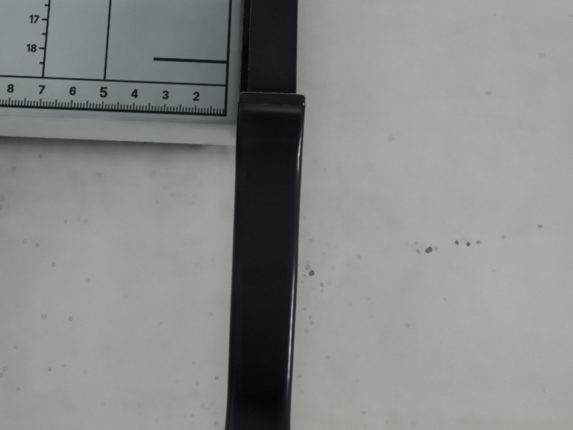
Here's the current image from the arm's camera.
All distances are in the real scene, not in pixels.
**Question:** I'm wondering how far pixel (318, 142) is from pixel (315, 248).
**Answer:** 40 millimeters

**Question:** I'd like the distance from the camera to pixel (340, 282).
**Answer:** 265 millimeters

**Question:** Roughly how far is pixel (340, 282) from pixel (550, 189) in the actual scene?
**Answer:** 86 millimeters

